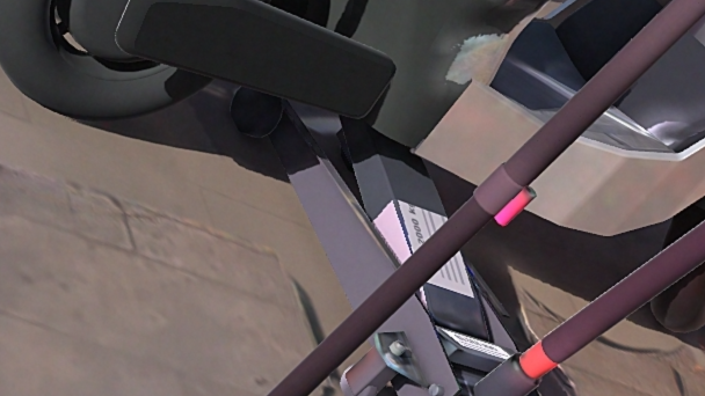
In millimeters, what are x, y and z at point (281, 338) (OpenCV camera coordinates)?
(-97, 192, 3853)

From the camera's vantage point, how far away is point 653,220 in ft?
14.181

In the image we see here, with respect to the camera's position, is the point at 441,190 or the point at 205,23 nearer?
the point at 205,23

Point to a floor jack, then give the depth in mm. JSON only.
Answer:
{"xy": [436, 367], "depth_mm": 3843}

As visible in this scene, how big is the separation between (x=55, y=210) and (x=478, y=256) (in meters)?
0.975

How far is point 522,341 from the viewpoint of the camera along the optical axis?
435.6cm

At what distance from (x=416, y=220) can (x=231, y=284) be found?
0.324 metres

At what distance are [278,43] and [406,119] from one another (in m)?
0.264

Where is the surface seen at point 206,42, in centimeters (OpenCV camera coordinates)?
(-19.4, -20.8, 376.2)

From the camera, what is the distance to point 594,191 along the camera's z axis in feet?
13.816

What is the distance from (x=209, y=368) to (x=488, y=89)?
0.635 metres

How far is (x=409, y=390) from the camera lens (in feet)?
12.690

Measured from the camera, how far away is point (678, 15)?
2957 mm

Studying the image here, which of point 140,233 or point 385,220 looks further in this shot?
point 385,220

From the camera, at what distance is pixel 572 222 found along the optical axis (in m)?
4.245

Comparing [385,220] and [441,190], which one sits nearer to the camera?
[385,220]

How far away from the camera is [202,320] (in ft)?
12.282

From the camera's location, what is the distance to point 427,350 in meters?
3.864
